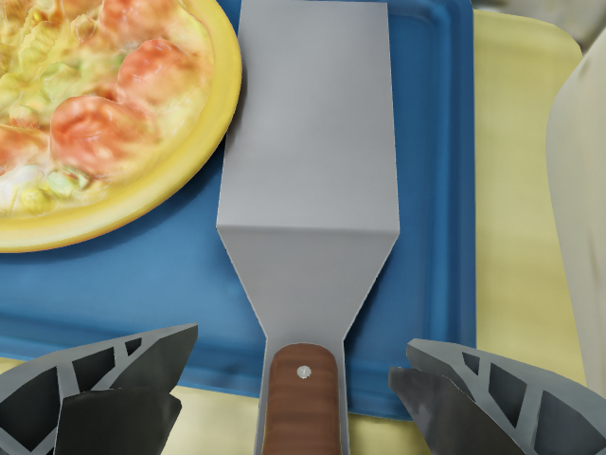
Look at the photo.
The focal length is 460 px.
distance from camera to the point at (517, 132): 0.22 metres
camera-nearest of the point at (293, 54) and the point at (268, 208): The point at (268, 208)
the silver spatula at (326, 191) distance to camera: 0.20 metres
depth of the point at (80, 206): 0.18 metres
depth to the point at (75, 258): 0.18 metres
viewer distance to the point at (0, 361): 0.17 metres
